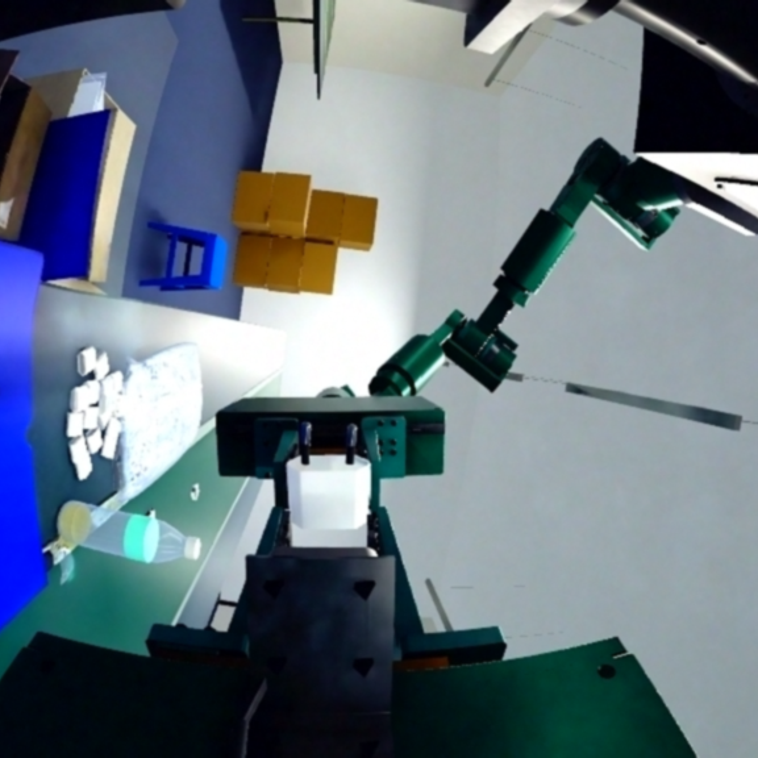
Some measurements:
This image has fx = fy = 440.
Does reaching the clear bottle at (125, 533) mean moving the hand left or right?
Left.

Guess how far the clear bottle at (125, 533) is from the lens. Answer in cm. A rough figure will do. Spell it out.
Fifty centimetres.

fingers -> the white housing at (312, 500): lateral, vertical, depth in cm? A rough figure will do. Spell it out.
Left: one centimetre, up: one centimetre, forward: one centimetre.

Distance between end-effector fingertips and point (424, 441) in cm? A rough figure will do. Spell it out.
Thirteen centimetres.

